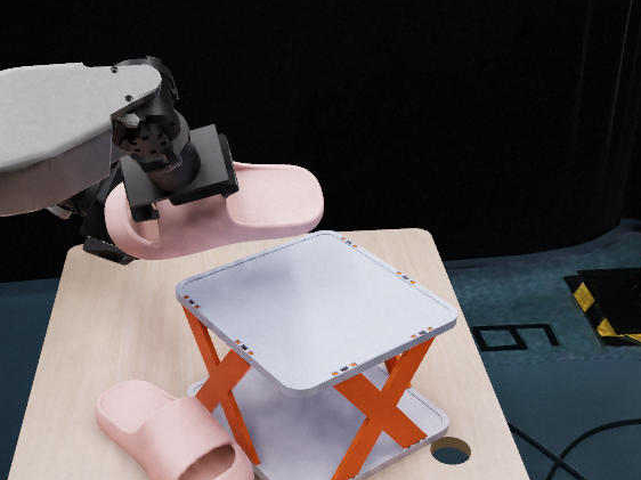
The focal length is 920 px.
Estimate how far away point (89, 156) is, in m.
0.776
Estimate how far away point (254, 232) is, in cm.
105.3
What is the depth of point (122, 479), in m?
1.070
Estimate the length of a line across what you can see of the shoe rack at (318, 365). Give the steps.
True size ≈ 31.0 cm
Opposite edges: (265, 249), (385, 468)
Size in pixels = √((385 − 265)² + (468 − 249)²) = 250 px
